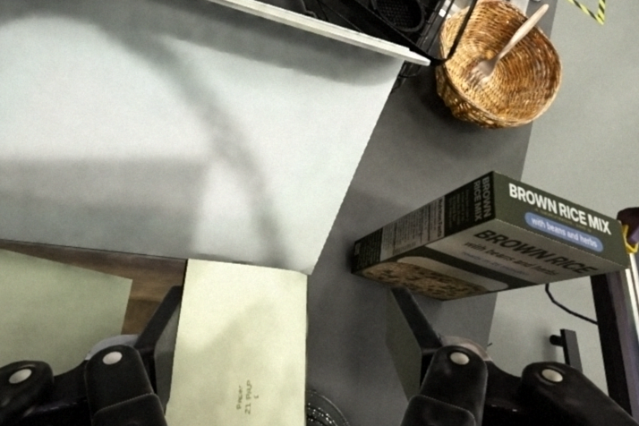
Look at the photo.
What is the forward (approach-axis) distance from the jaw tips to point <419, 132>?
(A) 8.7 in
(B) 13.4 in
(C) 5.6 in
B
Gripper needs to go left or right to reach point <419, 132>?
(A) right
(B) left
A
